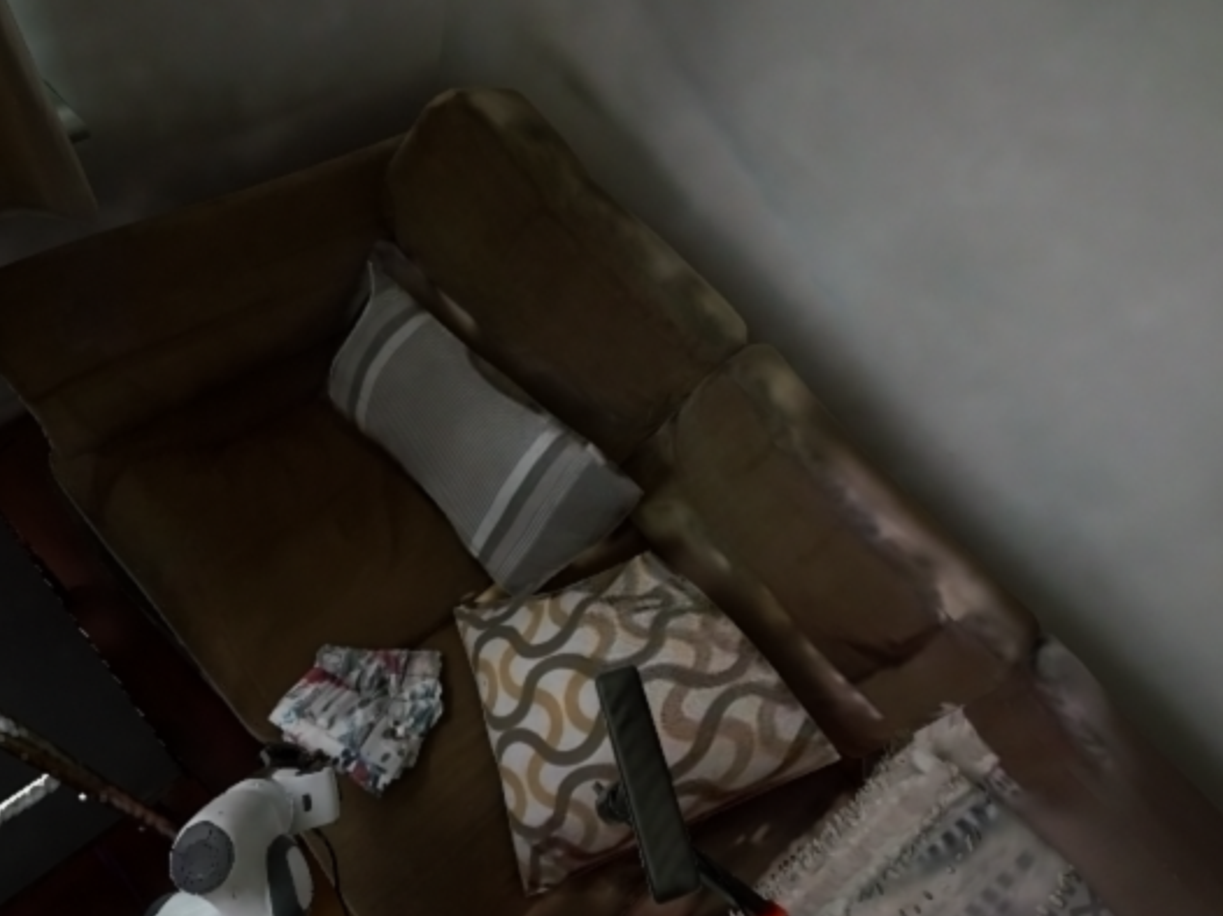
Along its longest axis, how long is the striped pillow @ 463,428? 0.58 m
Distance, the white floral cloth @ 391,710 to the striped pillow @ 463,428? 0.46 m
